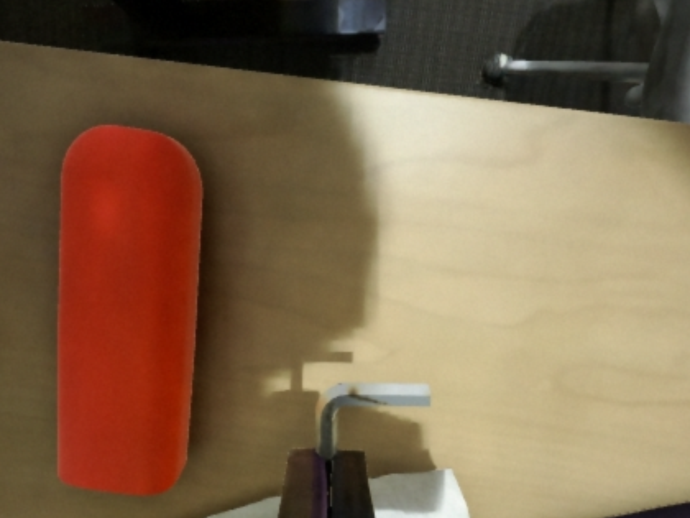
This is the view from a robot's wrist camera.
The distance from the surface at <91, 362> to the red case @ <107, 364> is 0.005 m.
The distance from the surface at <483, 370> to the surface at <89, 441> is 0.135 m.
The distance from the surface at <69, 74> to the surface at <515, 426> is 0.198 m.
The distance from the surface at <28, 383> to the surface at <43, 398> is 0.008 m.
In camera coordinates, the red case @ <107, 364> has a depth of 0.091 m.
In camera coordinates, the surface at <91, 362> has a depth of 0.090 m.
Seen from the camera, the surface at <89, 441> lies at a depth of 0.095 m.
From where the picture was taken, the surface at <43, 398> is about 0.113 m away.
